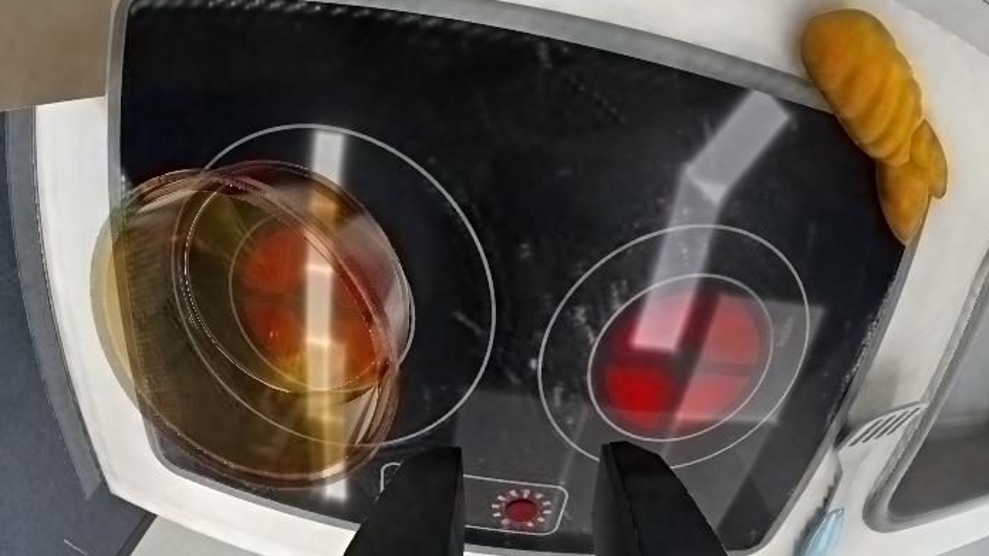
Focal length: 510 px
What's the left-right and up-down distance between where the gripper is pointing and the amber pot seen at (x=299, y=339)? 6.8 centimetres to the left, then 0.3 centimetres up
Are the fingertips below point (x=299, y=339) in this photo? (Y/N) Y
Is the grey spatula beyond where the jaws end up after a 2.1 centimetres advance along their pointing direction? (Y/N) Y
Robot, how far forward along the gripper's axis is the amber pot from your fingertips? 5.2 centimetres
